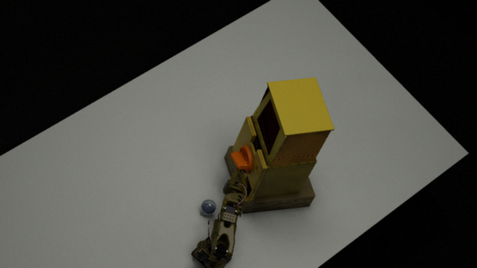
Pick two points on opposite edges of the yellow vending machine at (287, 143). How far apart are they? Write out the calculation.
Physical size ≈ 25.5 cm
Opposite edges: (244, 120), (316, 158)
Apparent size = √((316 - 244)² + (158 - 120)²) = 81 px
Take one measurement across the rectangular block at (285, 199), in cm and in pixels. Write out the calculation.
Physical size ≈ 20.7 cm
Opposite edges: (254, 212), (313, 189)
Apparent size = √((313 - 254)² + (212 - 189)²) = 63 px
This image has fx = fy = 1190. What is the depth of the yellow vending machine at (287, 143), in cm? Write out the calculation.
Depth = focal length × physical size / apparent size = 1190 × 25.5 / 81 = 374.6 cm
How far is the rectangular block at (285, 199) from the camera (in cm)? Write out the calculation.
Depth = focal length × physical size / apparent size = 1190 × 20.7 / 63 = 391.0 cm
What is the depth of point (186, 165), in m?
3.902
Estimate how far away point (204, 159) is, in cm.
393.2
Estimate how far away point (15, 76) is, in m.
4.829
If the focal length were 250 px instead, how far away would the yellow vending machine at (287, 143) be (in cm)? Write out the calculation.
Depth = focal length × physical size / apparent size = 250 × 25.5 / 81 = 78.7 cm
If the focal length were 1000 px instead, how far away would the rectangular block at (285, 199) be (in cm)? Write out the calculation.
Depth = focal length × physical size / apparent size = 1000 × 20.7 / 63 = 328.6 cm
